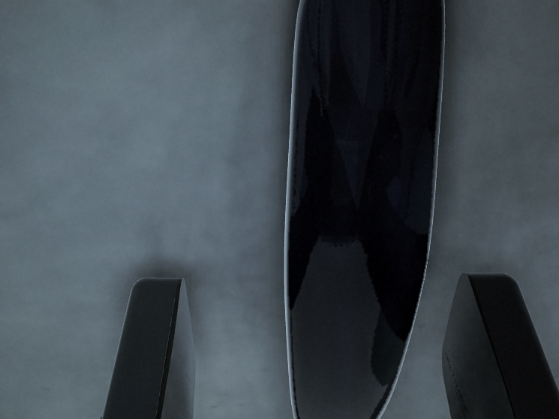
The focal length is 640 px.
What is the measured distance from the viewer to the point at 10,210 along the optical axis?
0.08m

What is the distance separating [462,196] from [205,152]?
0.04 metres

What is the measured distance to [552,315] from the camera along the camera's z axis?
11.8 centimetres

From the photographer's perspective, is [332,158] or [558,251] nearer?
[332,158]

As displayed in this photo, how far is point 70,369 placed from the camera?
0.11 m

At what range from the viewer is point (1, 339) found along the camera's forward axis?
10.4cm

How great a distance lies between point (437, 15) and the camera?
2.42 inches

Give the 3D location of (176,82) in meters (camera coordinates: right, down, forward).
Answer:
(-0.011, -0.014, 0.069)

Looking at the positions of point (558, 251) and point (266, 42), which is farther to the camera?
point (558, 251)

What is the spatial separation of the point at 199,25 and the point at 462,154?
38 mm

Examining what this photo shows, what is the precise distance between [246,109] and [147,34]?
0.01 metres

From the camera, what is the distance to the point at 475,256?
0.331 feet

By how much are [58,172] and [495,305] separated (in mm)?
57

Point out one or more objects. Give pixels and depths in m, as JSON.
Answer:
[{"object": "black utensil", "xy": [338, 285], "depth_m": 0.078}]

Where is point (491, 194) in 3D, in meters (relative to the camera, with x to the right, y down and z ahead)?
(0.030, -0.002, 0.090)

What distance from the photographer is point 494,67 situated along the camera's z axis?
0.07 m

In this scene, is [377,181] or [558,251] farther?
[558,251]

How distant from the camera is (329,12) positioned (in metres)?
0.06
